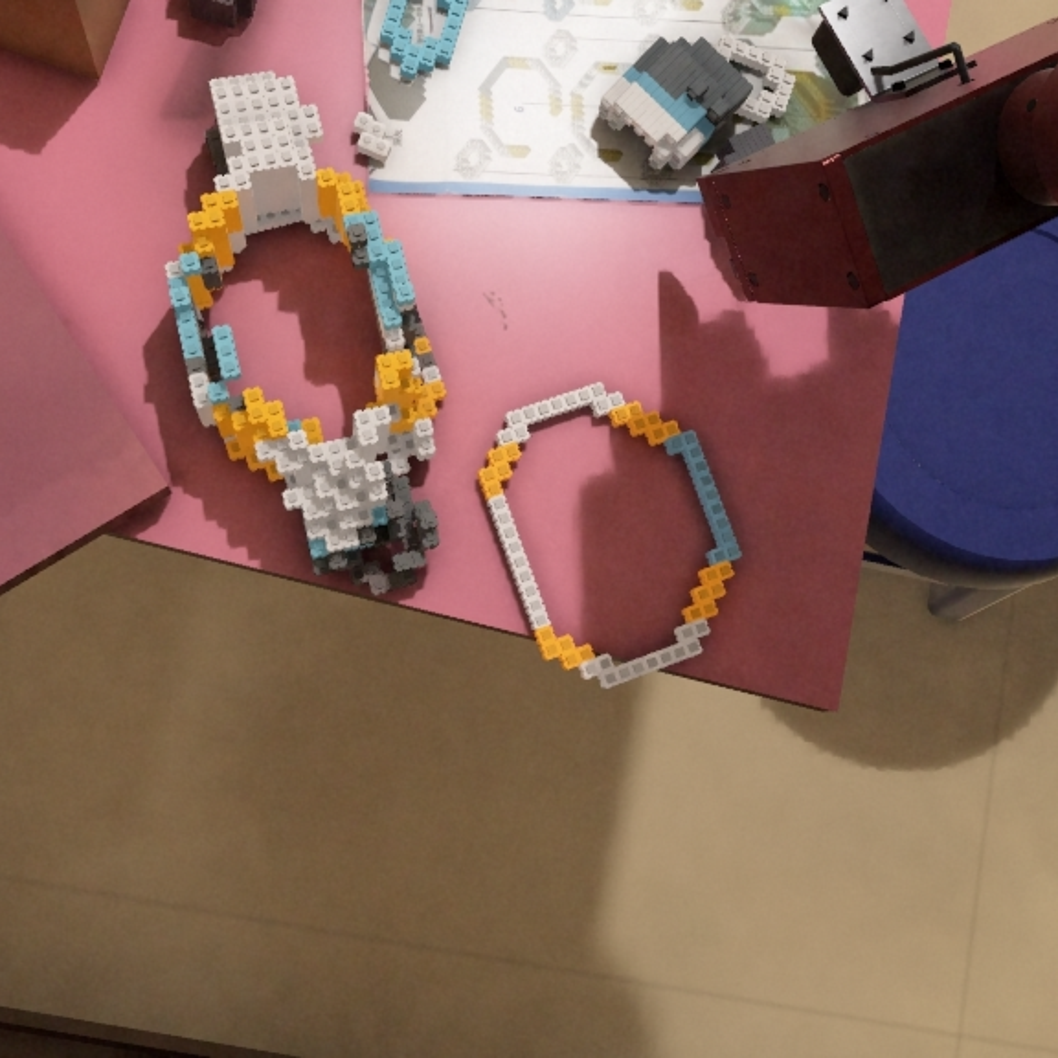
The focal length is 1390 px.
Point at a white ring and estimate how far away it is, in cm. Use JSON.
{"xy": [776, 78], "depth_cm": 56.9}
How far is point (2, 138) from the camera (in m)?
0.514
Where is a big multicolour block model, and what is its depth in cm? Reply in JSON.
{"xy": [256, 160], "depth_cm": 48.1}
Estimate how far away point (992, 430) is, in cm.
91.4
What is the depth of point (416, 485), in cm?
52.4
